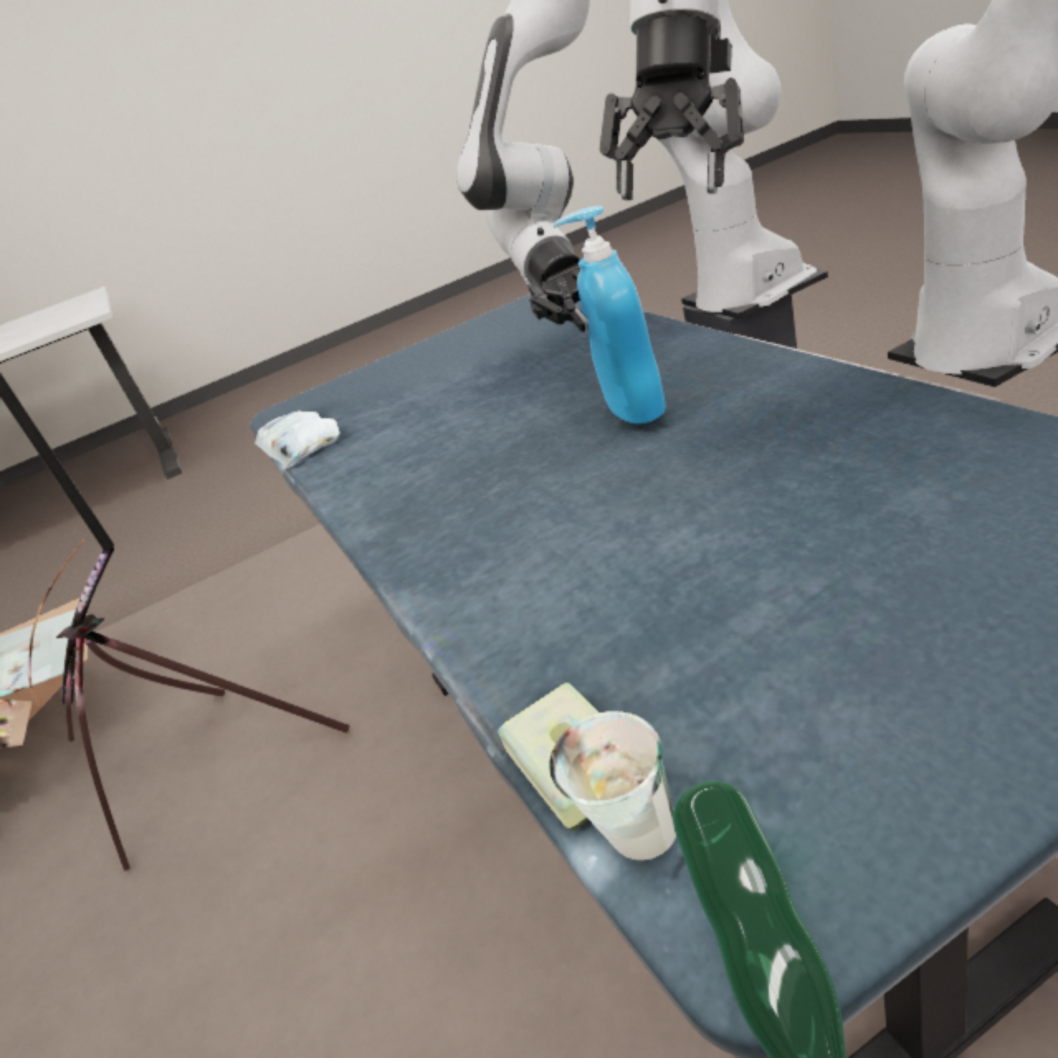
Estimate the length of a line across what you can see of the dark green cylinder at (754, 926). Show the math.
Real span ~ 5.2 cm
Edge pixels: (717, 940), (796, 911)
Apparent span = sqrt((796 - 717)**2 + (940 - 911)**2) = 84 px
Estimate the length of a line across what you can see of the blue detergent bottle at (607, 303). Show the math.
Real span ~ 29.6 cm
Edge pixels: (581, 210), (642, 423)
Apparent span = sqrt((642 - 581)**2 + (423 - 210)**2) = 222 px
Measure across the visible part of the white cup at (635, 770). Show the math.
Real span ~ 7.4 cm
Edge pixels: (588, 818), (661, 745)
Apparent span = sqrt((661 - 588)**2 + (818 - 745)**2) = 103 px
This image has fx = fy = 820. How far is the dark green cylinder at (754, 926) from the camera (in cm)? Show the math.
Depth = focal length * real span / apparent span = 820 * 5.2 / 84 = 50.8 cm
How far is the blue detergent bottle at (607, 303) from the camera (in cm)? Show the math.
Depth = focal length * real span / apparent span = 820 * 29.6 / 222 = 109.3 cm
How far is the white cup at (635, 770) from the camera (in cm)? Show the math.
Depth = focal length * real span / apparent span = 820 * 7.4 / 103 = 58.9 cm
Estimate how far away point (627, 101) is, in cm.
86.7
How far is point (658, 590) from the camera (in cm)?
88.0
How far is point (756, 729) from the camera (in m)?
0.692
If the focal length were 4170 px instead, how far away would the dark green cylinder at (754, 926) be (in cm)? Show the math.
Depth = focal length * real span / apparent span = 4170 * 5.2 / 84 = 258.1 cm
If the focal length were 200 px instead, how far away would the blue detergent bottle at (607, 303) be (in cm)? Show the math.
Depth = focal length * real span / apparent span = 200 * 29.6 / 222 = 26.7 cm
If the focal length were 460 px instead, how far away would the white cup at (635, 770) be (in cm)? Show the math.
Depth = focal length * real span / apparent span = 460 * 7.4 / 103 = 33.0 cm
